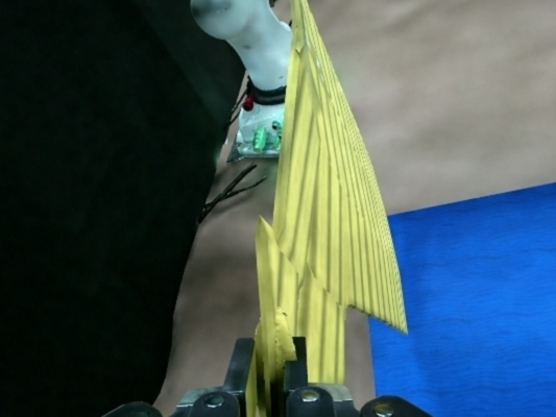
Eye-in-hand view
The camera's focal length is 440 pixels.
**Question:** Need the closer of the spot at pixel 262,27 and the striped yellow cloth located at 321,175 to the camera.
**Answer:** That would be the striped yellow cloth located at 321,175.

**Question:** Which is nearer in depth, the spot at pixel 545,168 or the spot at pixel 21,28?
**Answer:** It looks like the spot at pixel 21,28 is nearer.

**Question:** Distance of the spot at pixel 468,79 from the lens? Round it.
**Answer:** About 90 centimeters.

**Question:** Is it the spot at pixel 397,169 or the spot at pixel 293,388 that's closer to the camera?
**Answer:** It looks like the spot at pixel 293,388 is nearer.

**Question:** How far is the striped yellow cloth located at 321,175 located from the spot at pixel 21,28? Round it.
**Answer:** Estimated: 56 centimeters.

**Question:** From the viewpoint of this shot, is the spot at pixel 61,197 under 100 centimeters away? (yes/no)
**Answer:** yes

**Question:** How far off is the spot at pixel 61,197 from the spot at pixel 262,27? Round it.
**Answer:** Just about 42 centimeters.

